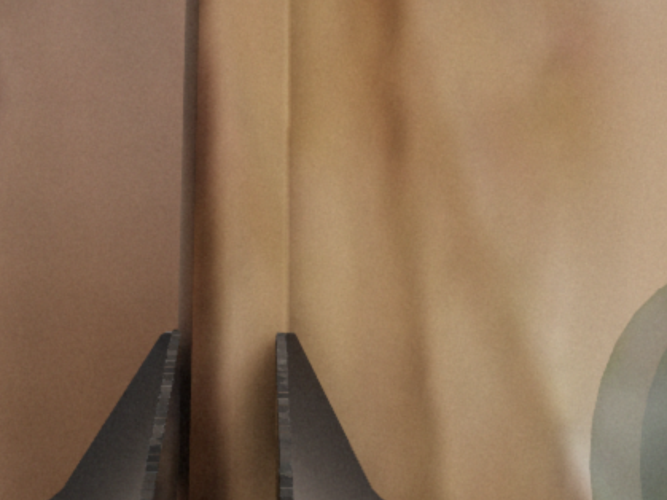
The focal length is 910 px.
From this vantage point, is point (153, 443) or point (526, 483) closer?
point (153, 443)

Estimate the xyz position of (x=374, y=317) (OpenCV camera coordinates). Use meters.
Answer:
(0.005, 0.009, 0.116)

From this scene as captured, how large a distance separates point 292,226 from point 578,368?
0.047 meters

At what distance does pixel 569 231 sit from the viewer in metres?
0.133

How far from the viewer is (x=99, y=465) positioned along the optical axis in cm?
7.7

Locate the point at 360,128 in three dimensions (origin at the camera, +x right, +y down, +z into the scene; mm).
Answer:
(4, -16, 119)

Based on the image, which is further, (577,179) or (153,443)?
(577,179)

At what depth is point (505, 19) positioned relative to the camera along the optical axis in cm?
13.3

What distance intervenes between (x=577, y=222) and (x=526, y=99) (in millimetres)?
19

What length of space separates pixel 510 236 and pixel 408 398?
28 mm

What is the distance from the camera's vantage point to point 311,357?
11.1cm

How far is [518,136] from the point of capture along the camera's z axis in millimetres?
131

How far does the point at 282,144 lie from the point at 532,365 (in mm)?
49

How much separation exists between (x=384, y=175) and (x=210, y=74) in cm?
3.0

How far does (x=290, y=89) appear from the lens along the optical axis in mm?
115

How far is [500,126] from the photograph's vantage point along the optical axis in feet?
0.426

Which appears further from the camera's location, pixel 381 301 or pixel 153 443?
pixel 381 301

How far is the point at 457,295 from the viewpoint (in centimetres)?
12.3

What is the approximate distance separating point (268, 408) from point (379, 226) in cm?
3.1

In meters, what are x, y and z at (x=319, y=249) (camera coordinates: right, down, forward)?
(-0.002, 0.000, 0.114)

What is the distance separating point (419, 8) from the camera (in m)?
0.126
